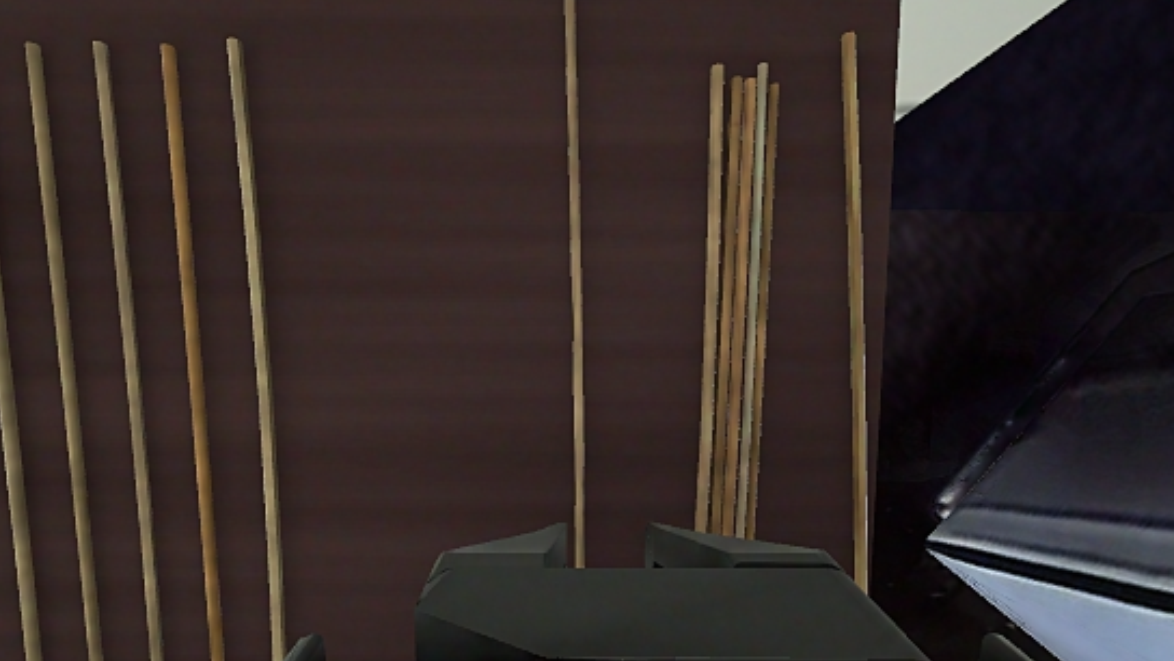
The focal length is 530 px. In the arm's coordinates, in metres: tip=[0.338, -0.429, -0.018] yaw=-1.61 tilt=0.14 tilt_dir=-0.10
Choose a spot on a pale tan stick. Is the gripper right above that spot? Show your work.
Pale tan stick: at (572, 119)
Going straight down, the gripper lands at: (601, 525)
Gap right in the image ≈ -0.010 m
Gap up in the image ≈ 0.133 m
Image right, in the arm's axes = (cos(yaw), sin(yaw)) = (cos(-1.61), sin(-1.61)) = (-0.039, -0.999)
Image up, in the arm's axes = (-sin(yaw), cos(yaw)) = (0.999, -0.039)
Move = gap right * image right + gap up * image up = -0.010 * (-0.039, -0.999) + 0.133 * (0.999, -0.039) = (0.133, 0.005) m
Goal = tip + move = (0.338, -0.429) + (0.133, 0.005) = (0.471, -0.424) m
Distance to move = sqrt(0.133^2 + 0.005^2) = 0.133 m
Lined up (within 0.02 m)? 0.133 >= 0.02, so no
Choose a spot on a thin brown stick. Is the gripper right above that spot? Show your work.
Thin brown stick: at (758, 353)
Going straight down, the gripper lands at: (601, 525)
Gap right in the image ≈ 0.052 m
Gap up in the image ≈ 0.059 m
Image right, in the arm's axes = (cos(yaw), sin(yaw)) = (cos(-1.61), sin(-1.61)) = (-0.039, -0.999)
Image up, in the arm's axes = (-sin(yaw), cos(yaw)) = (0.999, -0.039)
Move = gap right * image right + gap up * image up = 0.052 * (-0.039, -0.999) + 0.059 * (0.999, -0.039) = (0.057, -0.054) m
Goal = tip + move = (0.338, -0.429) + (0.057, -0.054) = (0.395, -0.483) m
Distance to move = sqrt(0.057^2 + (-0.054)^2) = 0.079 m
Lined up (within 0.02 m)? 0.079 >= 0.02, so no
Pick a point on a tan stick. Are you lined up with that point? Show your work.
Tan stick: at (853, 195)
Going straight down, the gripper lands at: (601, 525)
Gap right in the image ≈ 0.080 m
Gap up in the image ≈ 0.109 m
Image right, in the arm's axes = (cos(yaw), sin(yaw)) = (cos(-1.61), sin(-1.61)) = (-0.039, -0.999)
Image up, in the arm's axes = (-sin(yaw), cos(yaw)) = (0.999, -0.039)
Move = gap right * image right + gap up * image up = 0.080 * (-0.039, -0.999) + 0.109 * (0.999, -0.039) = (0.106, -0.084) m
Goal = tip + move = (0.338, -0.429) + (0.106, -0.084) = (0.444, -0.513) m
Distance to move = sqrt(0.106^2 + (-0.084)^2) = 0.135 m
Lined up (within 0.02 m)? 0.135 >= 0.02, so no
